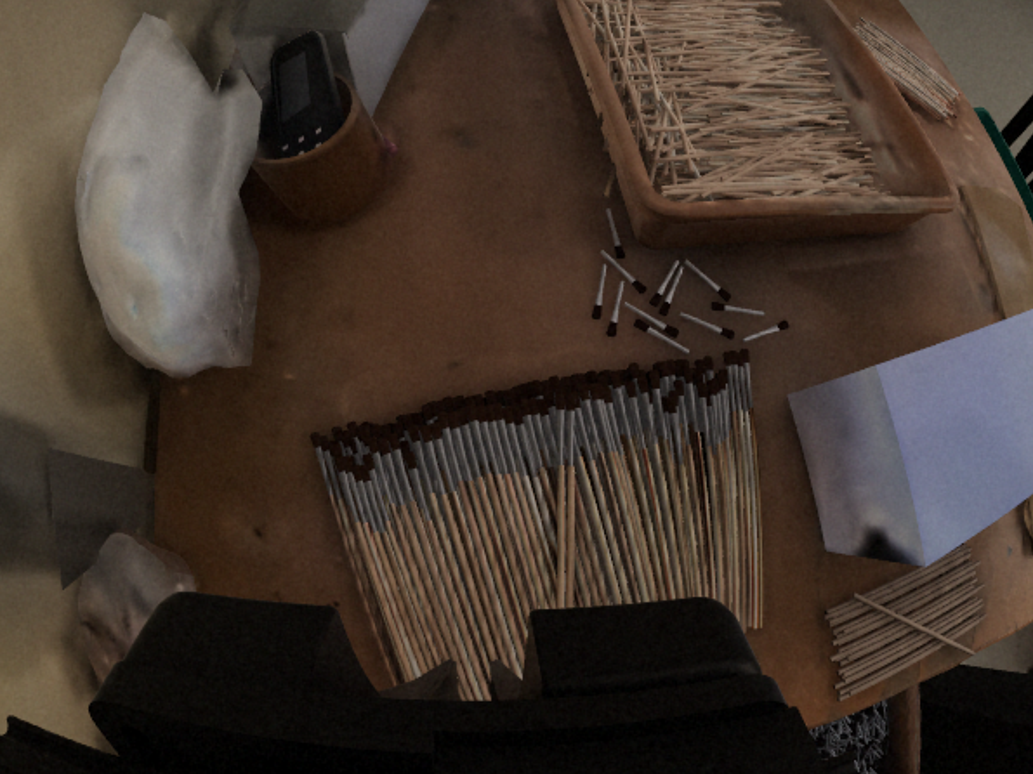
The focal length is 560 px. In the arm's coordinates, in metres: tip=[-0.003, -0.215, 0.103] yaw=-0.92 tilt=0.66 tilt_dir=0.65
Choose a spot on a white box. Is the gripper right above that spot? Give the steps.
White box: at (997, 415)
Going straight down, the gripper lands at: (481, 609)
Offset right in the image: about 0.313 m
Offset up in the image: about 0.080 m
Image right, in the arm's axes = (cos(yaw), sin(yaw)) = (cos(-0.92), sin(-0.92)) = (0.606, -0.796)
Image up, in the arm's axes = (-sin(yaw), cos(yaw)) = (0.796, 0.606)
Move = offset right * image right + offset up * image up = 0.313 * (0.606, -0.796) + 0.080 * (0.796, 0.606) = (0.253, -0.201) m
Goal = tip + move = (-0.003, -0.215) + (0.253, -0.201) = (0.250, -0.416) m
Length of the move = sqrt(0.253^2 + (-0.201)^2) = 0.323 m
Lined up (within 0.02 m)? 0.323 >= 0.02, so no
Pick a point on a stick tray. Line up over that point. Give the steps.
Stick tray: at (709, 103)
Going straight down, the gripper lands at: (481, 609)
Offset right in the image: about 0.182 m
Offset up in the image: about 0.351 m
Image right, in the arm's axes = (cos(yaw), sin(yaw)) = (cos(-0.92), sin(-0.92)) = (0.606, -0.796)
Image up, in the arm's axes = (-sin(yaw), cos(yaw)) = (0.796, 0.606)
Move = offset right * image right + offset up * image up = 0.182 * (0.606, -0.796) + 0.351 * (0.796, 0.606) = (0.390, 0.068) m
Goal = tip + move = (-0.003, -0.215) + (0.390, 0.068) = (0.387, -0.147) m
Length of the move = sqrt(0.390^2 + 0.068^2) = 0.396 m
Lined up before the move (within 0.02 m)? 0.396 >= 0.02, so no
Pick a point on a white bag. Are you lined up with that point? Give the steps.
White bag: at (153, 110)
Going straight down, the gripper lands at: (481, 609)
Offset right in the image: about -0.197 m
Offset up in the image: about 0.276 m
Image right, in the arm's axes = (cos(yaw), sin(yaw)) = (cos(-0.92), sin(-0.92)) = (0.606, -0.796)
Image up, in the arm's axes = (-sin(yaw), cos(yaw)) = (0.796, 0.606)
Move = offset right * image right + offset up * image up = -0.197 * (0.606, -0.796) + 0.276 * (0.796, 0.606) = (0.100, 0.324) m
Goal = tip + move = (-0.003, -0.215) + (0.100, 0.324) = (0.097, 0.109) m
Length of the move = sqrt(0.100^2 + 0.324^2) = 0.339 m
Lined up (within 0.02 m)? 0.339 >= 0.02, so no
